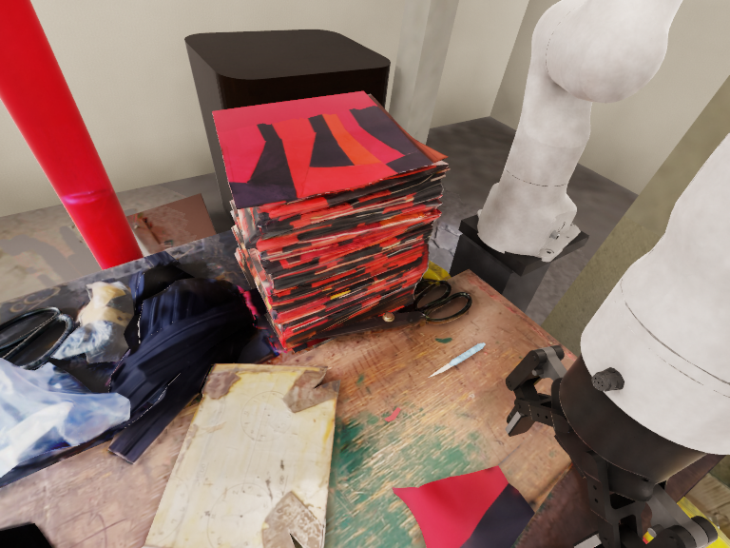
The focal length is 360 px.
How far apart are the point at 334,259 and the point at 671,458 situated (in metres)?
0.34

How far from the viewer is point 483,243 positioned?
0.72 m

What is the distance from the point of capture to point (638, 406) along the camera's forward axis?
17.4 centimetres

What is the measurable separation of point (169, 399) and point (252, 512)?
0.16 metres

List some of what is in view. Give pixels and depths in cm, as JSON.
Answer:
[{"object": "stacked patterned sheets", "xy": [335, 301], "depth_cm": 49.3}, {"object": "stained cream card", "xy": [273, 436], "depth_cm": 41.7}, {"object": "red patterned sheet", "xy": [343, 133], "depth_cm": 48.3}]

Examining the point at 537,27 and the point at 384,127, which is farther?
the point at 537,27

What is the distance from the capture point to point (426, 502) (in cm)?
37.8

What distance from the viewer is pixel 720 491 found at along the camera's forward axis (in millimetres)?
1029

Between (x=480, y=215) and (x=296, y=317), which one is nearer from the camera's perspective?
(x=296, y=317)

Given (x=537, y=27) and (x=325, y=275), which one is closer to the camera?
(x=325, y=275)

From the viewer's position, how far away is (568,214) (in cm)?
68.3

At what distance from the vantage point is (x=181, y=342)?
468 millimetres

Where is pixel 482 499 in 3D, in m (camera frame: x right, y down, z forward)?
(0.126, 0.243, 0.383)

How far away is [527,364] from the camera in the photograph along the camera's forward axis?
293mm

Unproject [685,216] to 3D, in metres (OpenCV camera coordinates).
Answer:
(0.133, -0.024, 0.147)

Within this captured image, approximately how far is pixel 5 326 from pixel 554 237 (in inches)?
36.03

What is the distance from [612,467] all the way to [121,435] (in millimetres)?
473

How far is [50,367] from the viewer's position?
0.47 meters
